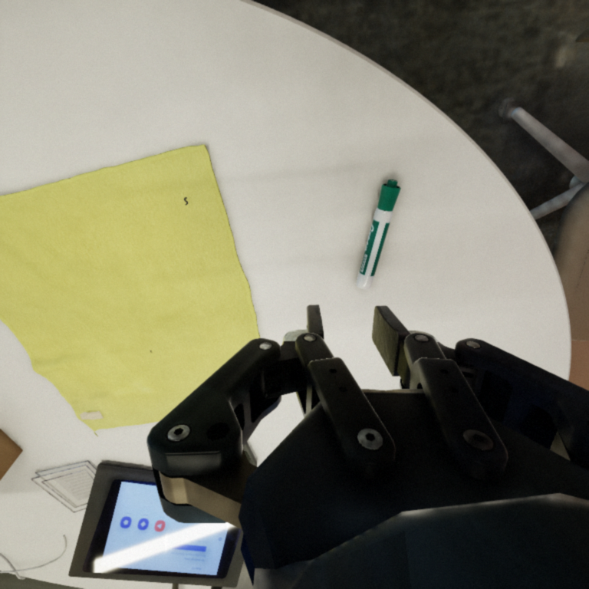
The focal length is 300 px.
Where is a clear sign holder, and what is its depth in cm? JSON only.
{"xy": [74, 482], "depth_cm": 54.9}
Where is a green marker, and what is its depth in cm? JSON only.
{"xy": [379, 226], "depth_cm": 30.8}
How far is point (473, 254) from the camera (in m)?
0.35
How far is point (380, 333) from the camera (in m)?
0.15
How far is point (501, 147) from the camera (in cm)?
95.0
